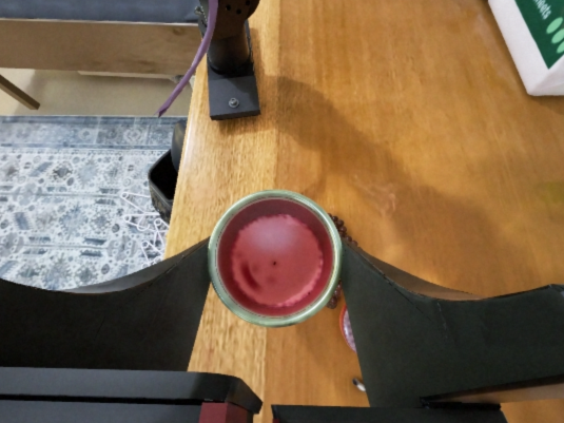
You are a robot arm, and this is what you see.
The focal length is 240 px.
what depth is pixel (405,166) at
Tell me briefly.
It's 0.345 m away.
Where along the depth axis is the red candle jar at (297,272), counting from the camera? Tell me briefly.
About 0.188 m.
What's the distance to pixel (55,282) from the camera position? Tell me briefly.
Estimated at 1.173 m.
